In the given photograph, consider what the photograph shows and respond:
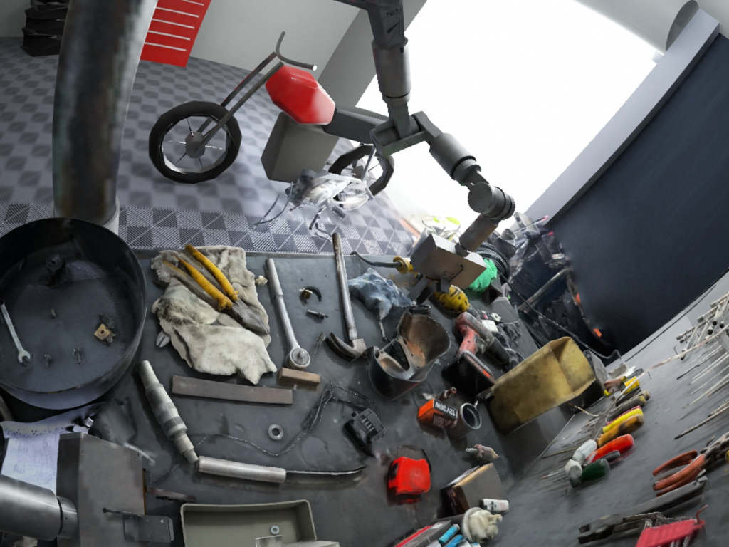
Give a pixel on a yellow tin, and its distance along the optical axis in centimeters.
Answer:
(517, 402), 69.0 centimeters

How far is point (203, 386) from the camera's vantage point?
1.479 feet

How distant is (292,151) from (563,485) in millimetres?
2122

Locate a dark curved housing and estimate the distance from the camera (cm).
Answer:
(427, 337), 74.1 cm

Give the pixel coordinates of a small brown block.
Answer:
(293, 375)

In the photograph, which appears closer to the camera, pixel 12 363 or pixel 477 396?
pixel 12 363

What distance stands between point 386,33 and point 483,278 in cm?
75.0

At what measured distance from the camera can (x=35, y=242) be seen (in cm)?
36.7

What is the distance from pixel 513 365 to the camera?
34.63 inches

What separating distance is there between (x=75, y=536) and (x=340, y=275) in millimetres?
677

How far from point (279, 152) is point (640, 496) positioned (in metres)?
2.204

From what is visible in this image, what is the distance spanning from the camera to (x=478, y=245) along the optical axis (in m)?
0.720

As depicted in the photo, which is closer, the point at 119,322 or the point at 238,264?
the point at 119,322

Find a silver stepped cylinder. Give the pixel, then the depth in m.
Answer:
(176, 426), 0.371 m

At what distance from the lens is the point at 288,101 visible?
1714 mm

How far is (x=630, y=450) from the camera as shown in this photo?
1.303 feet

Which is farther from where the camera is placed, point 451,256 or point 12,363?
point 451,256

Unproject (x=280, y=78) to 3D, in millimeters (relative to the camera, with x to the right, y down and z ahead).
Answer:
(-459, -1068, 1646)

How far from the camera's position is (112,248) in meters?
0.447

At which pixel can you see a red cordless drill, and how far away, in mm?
(480, 340), 847 mm

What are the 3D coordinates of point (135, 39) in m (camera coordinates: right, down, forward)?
(-0.324, -0.331, 0.331)

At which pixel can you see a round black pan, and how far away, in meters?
(94, 258), 0.453 meters

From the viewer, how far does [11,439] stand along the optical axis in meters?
0.227
